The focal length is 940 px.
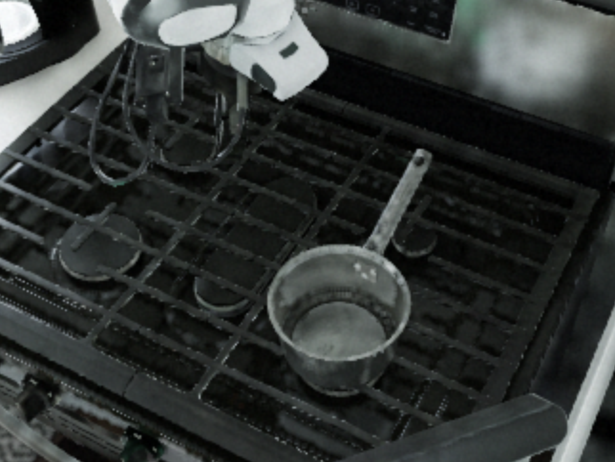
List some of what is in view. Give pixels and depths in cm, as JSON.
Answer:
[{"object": "stove grate", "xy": [573, 230], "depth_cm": 117.8}, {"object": "silver pot", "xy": [327, 331], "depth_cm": 108.1}]

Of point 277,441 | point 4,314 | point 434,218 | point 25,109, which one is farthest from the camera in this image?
point 25,109

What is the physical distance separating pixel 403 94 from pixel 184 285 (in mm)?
405

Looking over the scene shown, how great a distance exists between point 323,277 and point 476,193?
300 millimetres

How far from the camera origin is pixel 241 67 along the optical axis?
2.904 ft

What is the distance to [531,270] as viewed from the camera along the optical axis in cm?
117.6

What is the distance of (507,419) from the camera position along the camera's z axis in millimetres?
632

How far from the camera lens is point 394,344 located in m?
1.014

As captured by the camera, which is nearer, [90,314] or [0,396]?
[90,314]

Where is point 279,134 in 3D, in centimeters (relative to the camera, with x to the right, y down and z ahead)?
(-3.8, -13.4, 130.1)

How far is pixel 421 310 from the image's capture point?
117.9 centimetres

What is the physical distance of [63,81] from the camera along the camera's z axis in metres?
1.435

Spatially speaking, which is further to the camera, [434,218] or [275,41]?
[434,218]

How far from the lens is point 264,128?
1.309 m

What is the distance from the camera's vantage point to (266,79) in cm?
87.5

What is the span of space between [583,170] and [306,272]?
421mm

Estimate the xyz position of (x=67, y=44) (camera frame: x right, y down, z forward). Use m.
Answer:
(-0.372, -0.289, 1.454)

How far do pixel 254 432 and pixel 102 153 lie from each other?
52.8 cm
